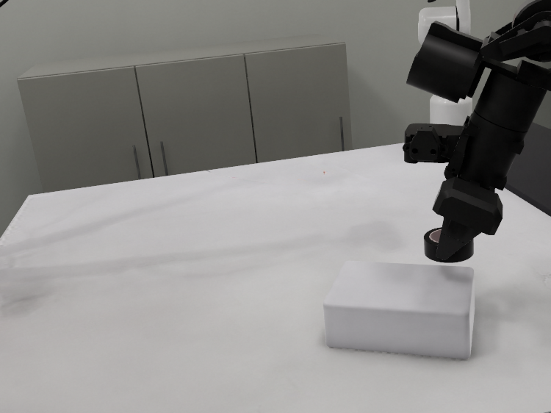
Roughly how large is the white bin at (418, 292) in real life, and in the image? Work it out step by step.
True size ≈ 15.6 cm
Edges: (323, 305), (474, 313)
Size in the image = √((474 − 323)² + (313 − 305)²) = 151 px
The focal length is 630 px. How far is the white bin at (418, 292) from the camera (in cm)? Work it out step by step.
Distance = focal length × true size / size in the image = 630 × 15.6 / 151 = 65.1 cm
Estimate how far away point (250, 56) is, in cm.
236.0
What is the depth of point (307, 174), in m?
1.267
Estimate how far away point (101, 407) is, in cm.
61.8
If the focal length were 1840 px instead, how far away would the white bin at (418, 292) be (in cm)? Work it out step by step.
Distance = focal length × true size / size in the image = 1840 × 15.6 / 151 = 190.1 cm
